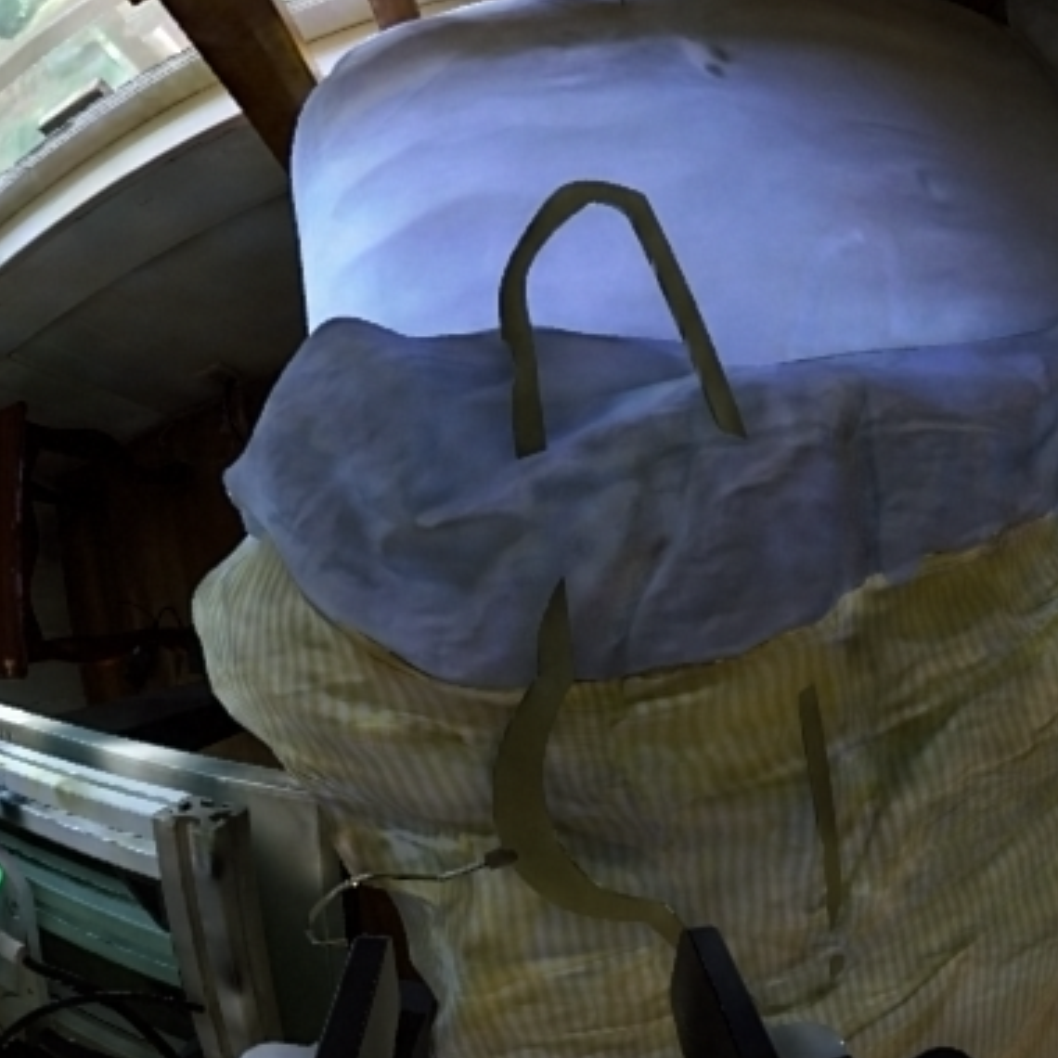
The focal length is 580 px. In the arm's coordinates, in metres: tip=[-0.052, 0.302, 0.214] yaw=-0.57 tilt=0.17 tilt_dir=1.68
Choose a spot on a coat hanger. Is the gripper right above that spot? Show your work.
Coat hanger: pixel (524, 758)
Where the gripper would land: (552, 781)
Gap right in the picture ≈ -0.009 m
Gap up in the picture ≈ 0.013 m
Picture right, in the arm's axes = (cos(yaw), sin(yaw)) = (cos(-0.57), sin(-0.57)) = (0.842, -0.540)
Picture up, in the arm's axes = (-sin(yaw), cos(yaw)) = (0.540, 0.842)
Move = gap right × picture right + gap up × picture up = -0.009 × (0.842, -0.540) + 0.013 × (0.540, 0.842) = (-0.001, 0.016) m
Goal = tip + move = (-0.052, 0.302) + (-0.001, 0.016) = (-0.053, 0.318) m
Length of the move = √((-0.001)² + 0.016²) = 0.016 m
Lined up (within 0.02 m)? 0.016 < 0.02, so yes
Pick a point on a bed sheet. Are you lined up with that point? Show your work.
Bed sheet: pixel (755, 524)
Where the gripper would land: (552, 781)
Gap right in the picture ≈ 0.069 m
Gap up in the picture ≈ 0.096 m
Picture right, in the arm's axes = (cos(yaw), sin(yaw)) = (cos(-0.57), sin(-0.57)) = (0.842, -0.540)
Picture up, in the arm's axes = (-sin(yaw), cos(yaw)) = (0.540, 0.842)
Move = gap right × picture right + gap up × picture up = 0.069 × (0.842, -0.540) + 0.096 × (0.540, 0.842) = (0.110, 0.044) m
Goal = tip + move = (-0.052, 0.302) + (0.110, 0.044) = (0.058, 0.346) m
Length of the move = √(0.110² + 0.044²) = 0.118 m
Lined up (within 0.02 m)? 0.118 ≥ 0.02, so no
